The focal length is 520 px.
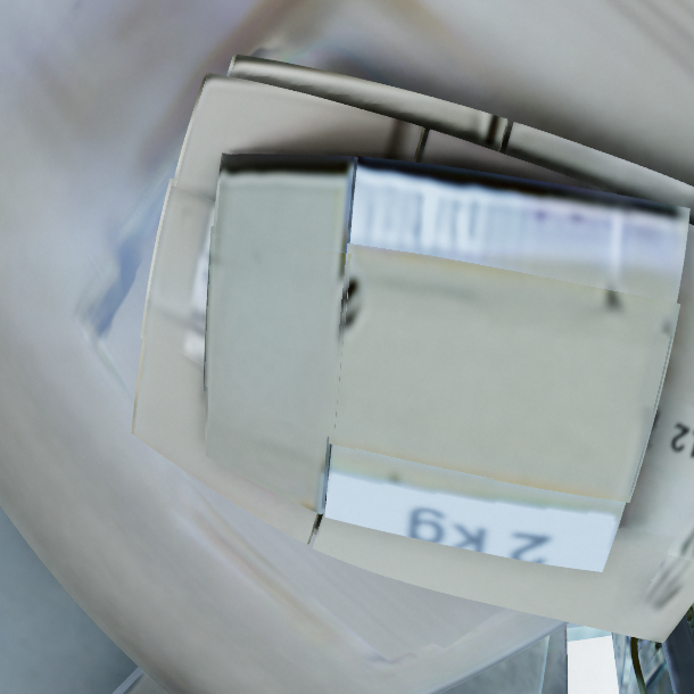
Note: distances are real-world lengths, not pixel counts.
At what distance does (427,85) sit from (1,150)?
0.374 meters

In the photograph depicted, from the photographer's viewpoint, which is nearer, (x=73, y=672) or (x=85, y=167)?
(x=85, y=167)

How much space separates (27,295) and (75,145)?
0.135 m

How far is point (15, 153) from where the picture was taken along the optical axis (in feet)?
1.173

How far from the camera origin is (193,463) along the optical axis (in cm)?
27.8

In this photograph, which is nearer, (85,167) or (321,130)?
(321,130)

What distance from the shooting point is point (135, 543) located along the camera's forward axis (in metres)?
0.399

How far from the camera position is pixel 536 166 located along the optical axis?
188 mm

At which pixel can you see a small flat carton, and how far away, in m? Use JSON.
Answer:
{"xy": [434, 280], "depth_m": 0.190}

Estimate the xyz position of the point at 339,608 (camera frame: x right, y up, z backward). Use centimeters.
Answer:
(-0.9, -18.8, -34.0)

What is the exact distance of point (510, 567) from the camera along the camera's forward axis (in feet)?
0.760

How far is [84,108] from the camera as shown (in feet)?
1.054

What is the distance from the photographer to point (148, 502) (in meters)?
0.379

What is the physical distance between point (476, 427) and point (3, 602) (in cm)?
64.7

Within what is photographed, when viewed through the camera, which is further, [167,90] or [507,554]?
[167,90]

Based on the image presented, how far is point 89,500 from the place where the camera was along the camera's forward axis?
1.340 ft

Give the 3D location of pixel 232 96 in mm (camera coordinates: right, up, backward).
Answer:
(-58, 120, -226)

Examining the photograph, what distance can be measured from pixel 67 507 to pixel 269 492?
0.288 meters
